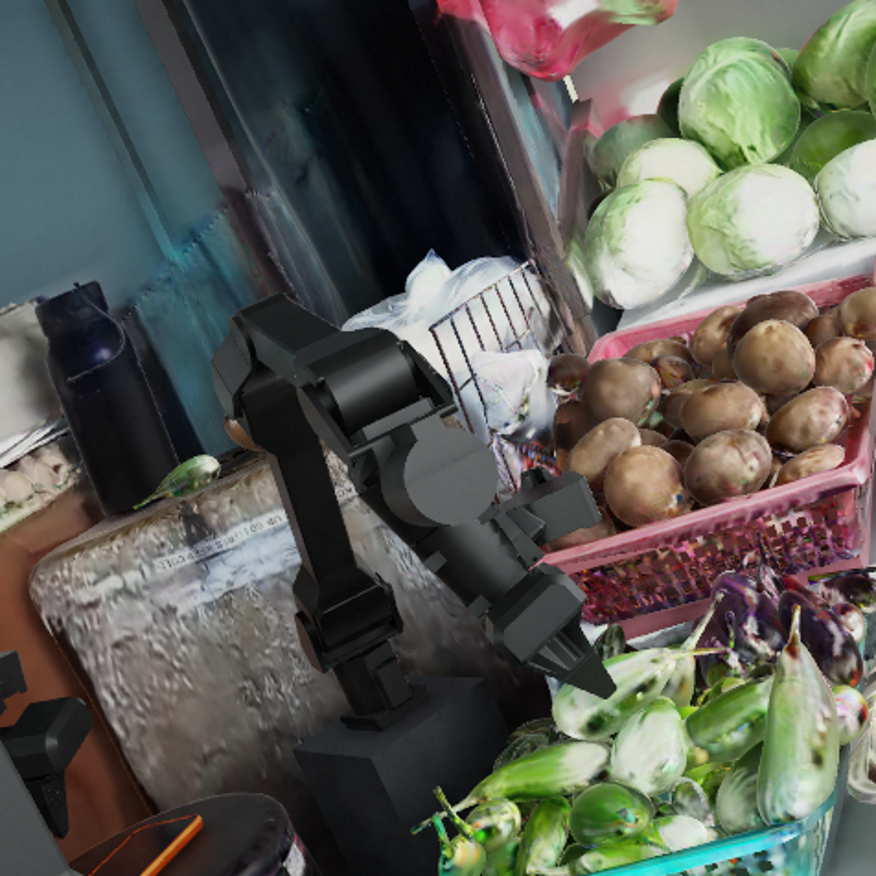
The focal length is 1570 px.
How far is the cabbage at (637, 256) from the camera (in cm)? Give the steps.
Actual size: about 13.8 cm
Endpoints: (635, 182), (640, 306)
Size in the image = sqrt((640 - 635)^2 + (306 - 182)^2) = 124 px
Distance = focal length * actual size / size in the image = 1570 * 13.8 / 124 = 174.7 cm
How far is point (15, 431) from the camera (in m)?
1.79
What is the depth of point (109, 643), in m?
1.66
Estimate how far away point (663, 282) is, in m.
1.67
